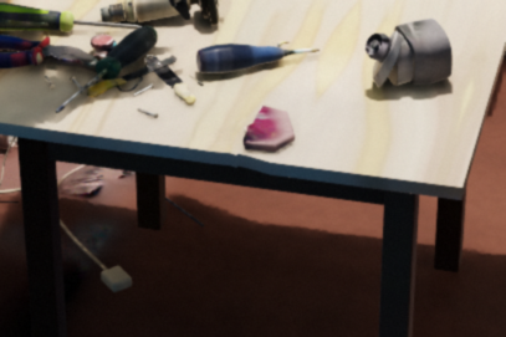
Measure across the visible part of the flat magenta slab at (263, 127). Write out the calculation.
True span: about 5.8 cm
Opposite edges: (245, 126), (293, 131)
Span in the image = sqrt((293 - 245)^2 + (131 - 126)^2) = 48 px
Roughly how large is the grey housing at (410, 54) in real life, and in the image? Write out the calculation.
True span: about 10.0 cm
Opposite edges: (374, 64), (451, 45)
Span in the image = sqrt((451 - 374)^2 + (64 - 45)^2) = 79 px
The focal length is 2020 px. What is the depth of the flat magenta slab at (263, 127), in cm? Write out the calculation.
Distance = focal length * true span / span in the image = 2020 * 5.8 / 48 = 244.1 cm
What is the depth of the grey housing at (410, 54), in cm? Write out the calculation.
Distance = focal length * true span / span in the image = 2020 * 10.0 / 79 = 255.7 cm
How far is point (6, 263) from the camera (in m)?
3.106
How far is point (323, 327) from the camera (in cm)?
295.3
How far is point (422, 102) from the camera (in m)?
2.509
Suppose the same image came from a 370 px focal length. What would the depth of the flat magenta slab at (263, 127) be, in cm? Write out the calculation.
Distance = focal length * true span / span in the image = 370 * 5.8 / 48 = 44.7 cm
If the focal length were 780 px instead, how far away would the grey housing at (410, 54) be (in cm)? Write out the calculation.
Distance = focal length * true span / span in the image = 780 * 10.0 / 79 = 98.7 cm
